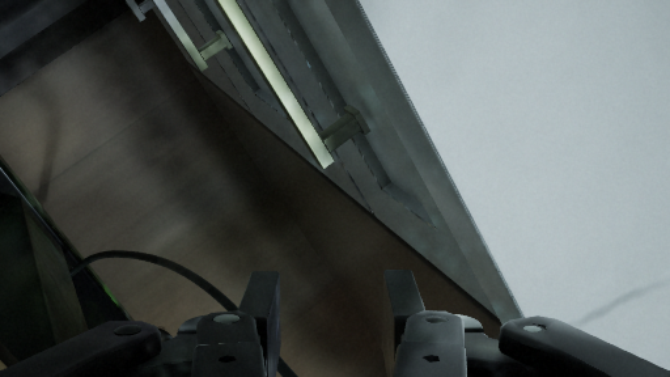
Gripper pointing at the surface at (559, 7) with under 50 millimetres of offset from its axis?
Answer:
nope
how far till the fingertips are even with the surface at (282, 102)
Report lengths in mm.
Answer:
approximately 189 millimetres
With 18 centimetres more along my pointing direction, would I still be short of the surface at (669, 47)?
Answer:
nope
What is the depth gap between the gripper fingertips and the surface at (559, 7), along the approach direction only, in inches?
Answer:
approximately 2.6 inches
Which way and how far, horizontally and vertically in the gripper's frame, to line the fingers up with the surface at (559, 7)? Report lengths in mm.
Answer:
73 millimetres right and 79 millimetres up
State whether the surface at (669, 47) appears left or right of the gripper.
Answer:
right
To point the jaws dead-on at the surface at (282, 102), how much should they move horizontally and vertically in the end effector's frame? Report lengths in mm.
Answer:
25 millimetres left and 38 millimetres up
